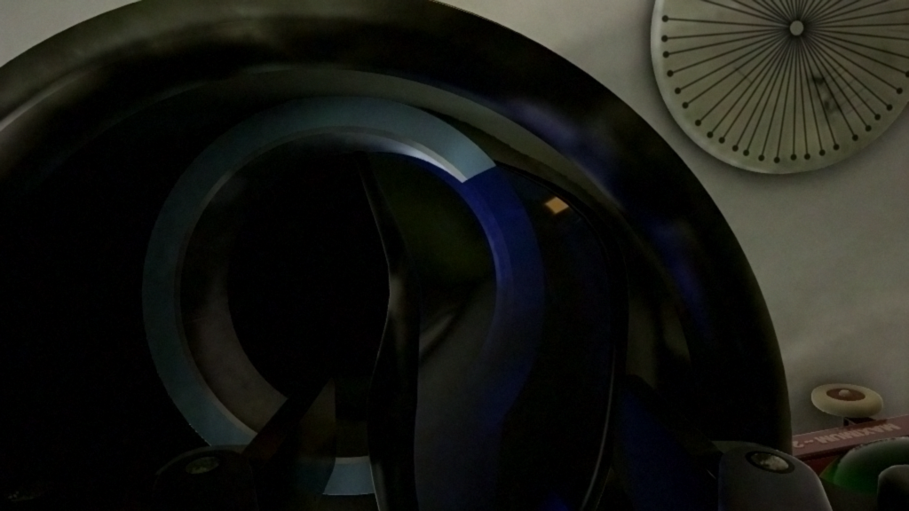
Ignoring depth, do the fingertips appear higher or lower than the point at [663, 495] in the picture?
Higher
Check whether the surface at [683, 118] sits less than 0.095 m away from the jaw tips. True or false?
False
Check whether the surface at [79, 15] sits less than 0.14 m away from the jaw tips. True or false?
False
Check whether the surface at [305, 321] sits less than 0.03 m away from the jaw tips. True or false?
False
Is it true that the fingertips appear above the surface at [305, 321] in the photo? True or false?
False
